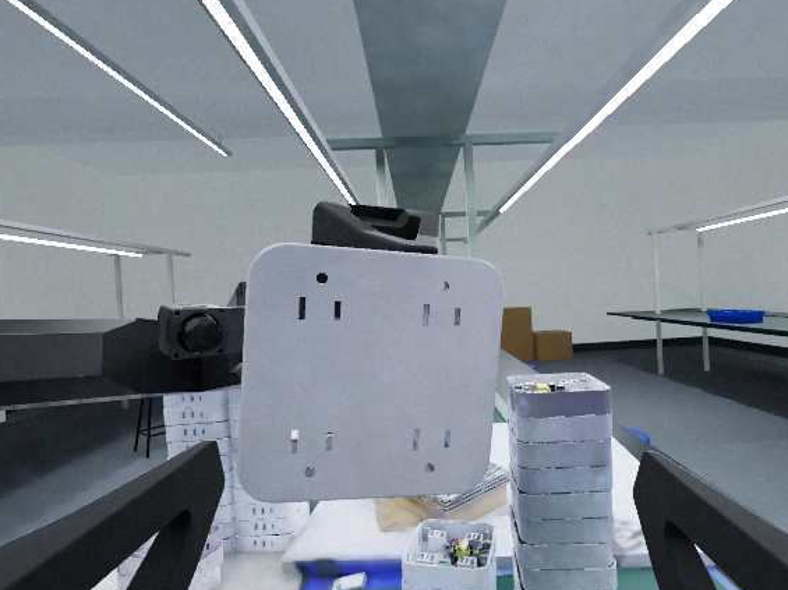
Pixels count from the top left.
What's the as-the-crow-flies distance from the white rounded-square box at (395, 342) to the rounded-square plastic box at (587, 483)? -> 14.1 in
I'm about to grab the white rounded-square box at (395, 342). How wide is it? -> 3.7 in
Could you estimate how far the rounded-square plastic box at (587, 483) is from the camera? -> 17.3 in
